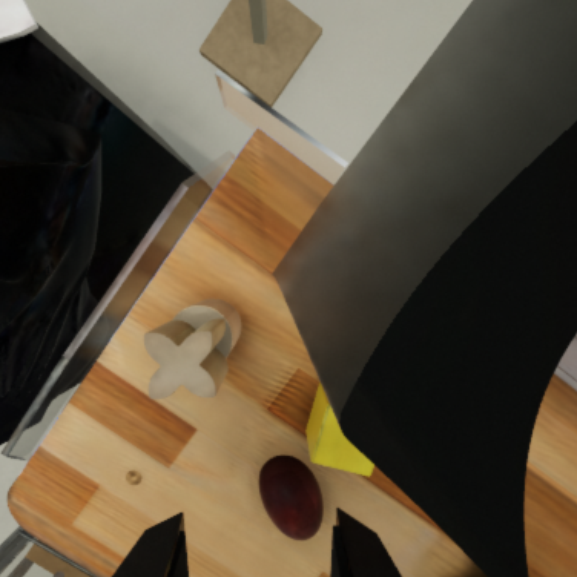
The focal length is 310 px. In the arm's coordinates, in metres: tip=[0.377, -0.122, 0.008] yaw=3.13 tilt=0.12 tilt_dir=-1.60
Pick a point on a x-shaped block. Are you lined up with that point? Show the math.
X-shaped block: pixel (195, 352)
Where the gripper would land: (272, 411)
Offset right in the picture ~ -0.025 m
Offset up in the picture ~ 0.049 m
Picture right, in the arm's axes = (cos(yaw), sin(yaw)) = (cos(3.13), sin(3.13)) = (-1.000, 0.012)
Picture up, in the arm's axes = (-sin(yaw), cos(yaw)) = (-0.012, -1.000)
Move = offset right * picture right + offset up * picture up = -0.025 * (-1.000, 0.012) + 0.049 * (-0.012, -1.000) = (0.024, -0.049) m
Goal = tip + move = (0.377, -0.122) + (0.024, -0.049) = (0.401, -0.171) m
Length of the move = sqrt(0.024**2 + (-0.049)**2) = 0.055 m
Lined up (within 0.02 m)? 0.055 >= 0.02, so no
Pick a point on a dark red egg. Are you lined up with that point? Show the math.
Dark red egg: pixel (295, 481)
Where the gripper would land: (272, 411)
Offset right in the picture ~ 0.012 m
Offset up in the picture ~ -0.033 m
Picture right, in the arm's axes = (cos(yaw), sin(yaw)) = (cos(3.13), sin(3.13)) = (-1.000, 0.012)
Picture up, in the arm's axes = (-sin(yaw), cos(yaw)) = (-0.012, -1.000)
Move = offset right * picture right + offset up * picture up = 0.012 * (-1.000, 0.012) + (-0.033) * (-0.012, -1.000) = (-0.012, 0.033) m
Goal = tip + move = (0.377, -0.122) + (-0.012, 0.033) = (0.365, -0.089) m
Length of the move = sqrt((-0.012)**2 + 0.033**2) = 0.035 m
Lined up (within 0.02 m)? 0.035 >= 0.02, so no
